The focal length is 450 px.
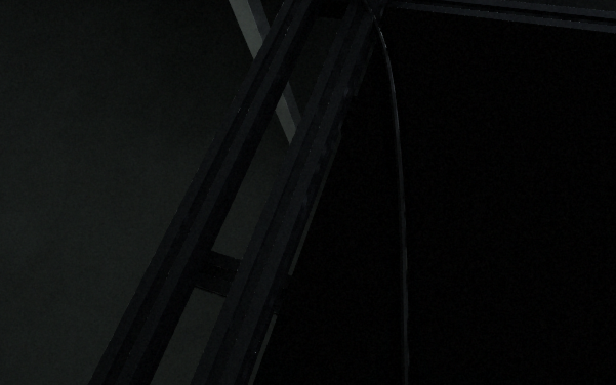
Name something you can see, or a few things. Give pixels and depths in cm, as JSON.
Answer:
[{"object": "wires", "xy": [405, 321], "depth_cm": 33.5}]

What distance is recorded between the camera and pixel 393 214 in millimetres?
376

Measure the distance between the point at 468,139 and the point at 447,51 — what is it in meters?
0.104

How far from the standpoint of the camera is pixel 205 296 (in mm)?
1169

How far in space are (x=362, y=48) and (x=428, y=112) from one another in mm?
91

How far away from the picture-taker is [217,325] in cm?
34.2

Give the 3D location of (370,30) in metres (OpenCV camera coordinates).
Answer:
(0.064, -0.166, 0.444)

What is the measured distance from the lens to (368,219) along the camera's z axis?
0.378 meters

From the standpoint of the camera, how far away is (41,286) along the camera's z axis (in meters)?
1.266

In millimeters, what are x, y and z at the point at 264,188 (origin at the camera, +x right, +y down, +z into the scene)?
(-117, -14, 1264)

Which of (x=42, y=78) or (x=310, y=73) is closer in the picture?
(x=310, y=73)

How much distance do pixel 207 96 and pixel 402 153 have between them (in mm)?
1153

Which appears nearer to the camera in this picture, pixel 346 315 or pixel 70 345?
pixel 346 315

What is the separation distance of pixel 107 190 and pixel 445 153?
119.9 centimetres

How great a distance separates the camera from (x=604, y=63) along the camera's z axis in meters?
0.397

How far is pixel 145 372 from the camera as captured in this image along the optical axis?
358 mm

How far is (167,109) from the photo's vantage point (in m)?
1.450
